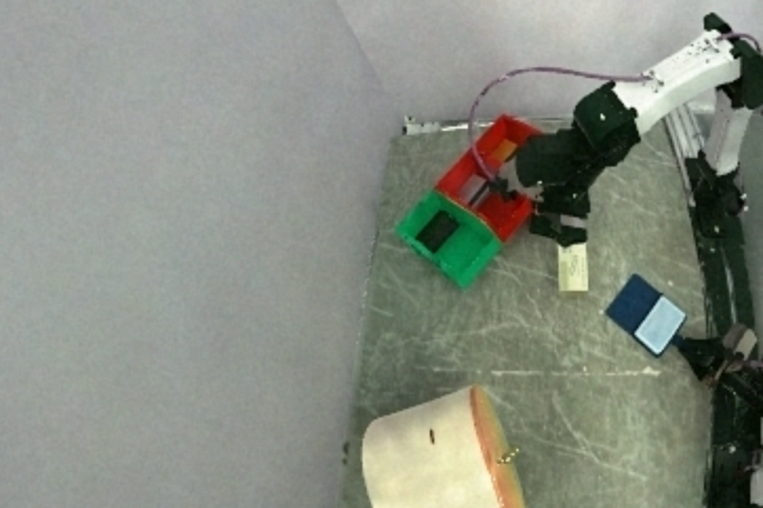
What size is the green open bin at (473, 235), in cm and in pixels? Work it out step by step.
Physical size ≈ 18.6 cm
Opposite edges: (415, 206), (484, 265)
Size in the image = sqrt((484 - 415)^2 + (265 - 206)^2) = 91 px
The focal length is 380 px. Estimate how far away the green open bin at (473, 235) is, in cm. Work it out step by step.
Distance = focal length * physical size / size in the image = 380 * 18.6 / 91 = 77.7 cm
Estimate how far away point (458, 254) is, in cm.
80.3
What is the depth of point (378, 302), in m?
0.830
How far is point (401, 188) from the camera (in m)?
0.930
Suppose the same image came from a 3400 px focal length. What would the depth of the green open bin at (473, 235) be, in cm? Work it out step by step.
Distance = focal length * physical size / size in the image = 3400 * 18.6 / 91 = 694.9 cm
